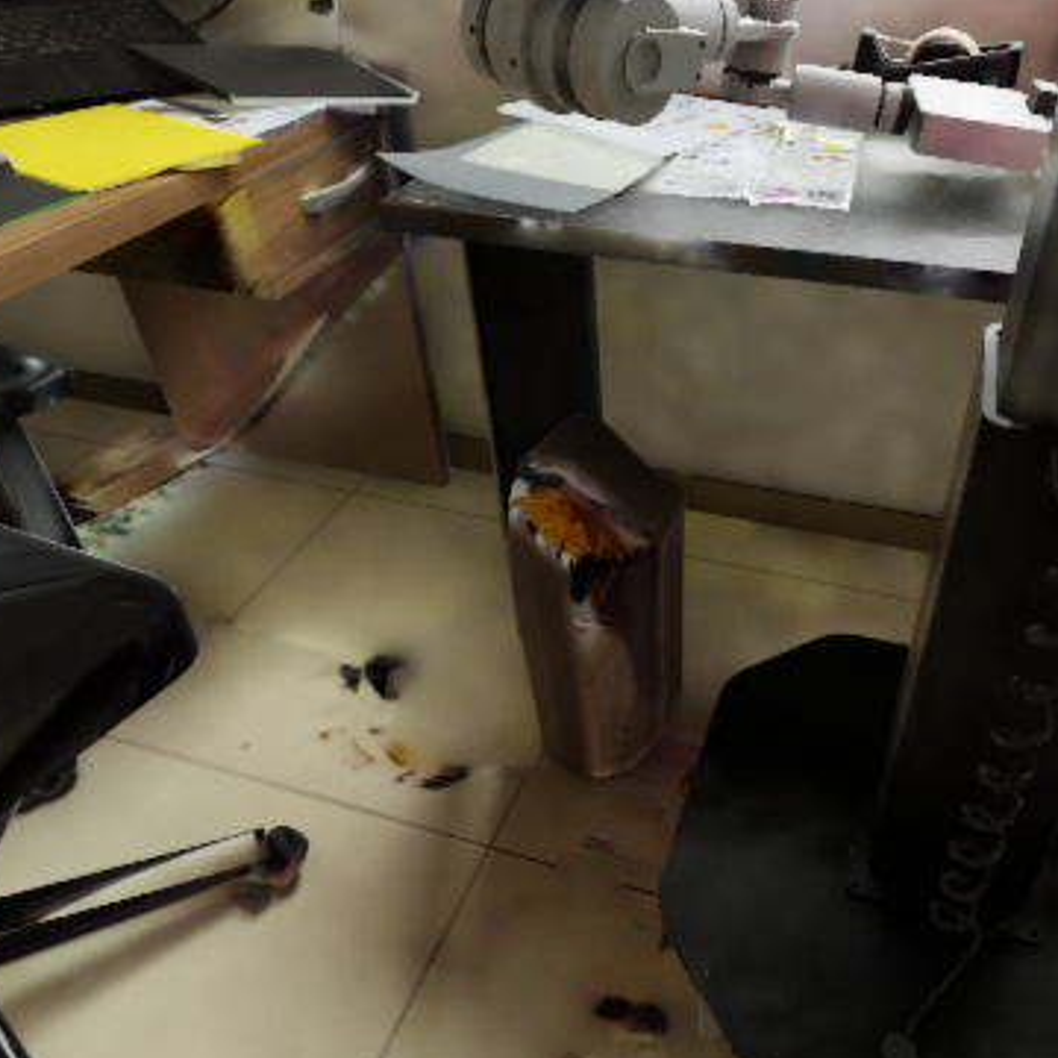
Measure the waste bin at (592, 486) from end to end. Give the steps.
Real span ~ 49.4 cm
Edge pixels: (589, 775), (600, 420)
Span in the image = sqrt((600 - 589)**2 + (775 - 420)**2) = 355 px
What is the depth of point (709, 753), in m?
0.98
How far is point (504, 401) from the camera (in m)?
1.23
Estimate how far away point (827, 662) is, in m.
1.08
